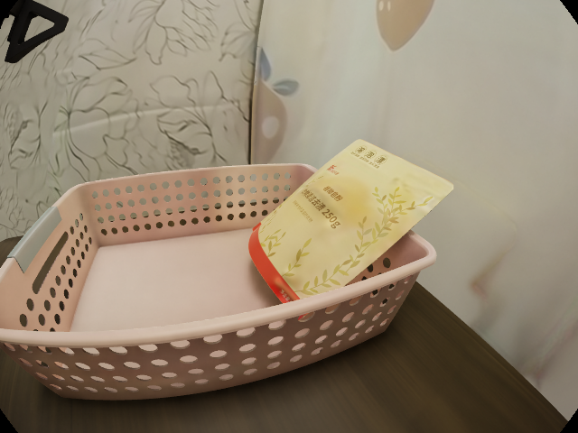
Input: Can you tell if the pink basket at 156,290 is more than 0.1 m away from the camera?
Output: yep
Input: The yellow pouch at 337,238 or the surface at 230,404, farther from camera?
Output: That's the yellow pouch at 337,238.
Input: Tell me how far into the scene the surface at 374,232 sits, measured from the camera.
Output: Approximately 0.162 m.
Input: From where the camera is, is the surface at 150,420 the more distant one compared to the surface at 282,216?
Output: nope
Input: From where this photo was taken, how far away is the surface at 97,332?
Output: About 0.063 m from the camera.
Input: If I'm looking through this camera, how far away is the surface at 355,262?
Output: The depth is 0.160 m.
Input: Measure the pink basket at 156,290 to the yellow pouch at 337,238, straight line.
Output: Looks like 0.166 m.
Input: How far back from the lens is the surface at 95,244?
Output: About 0.219 m from the camera.
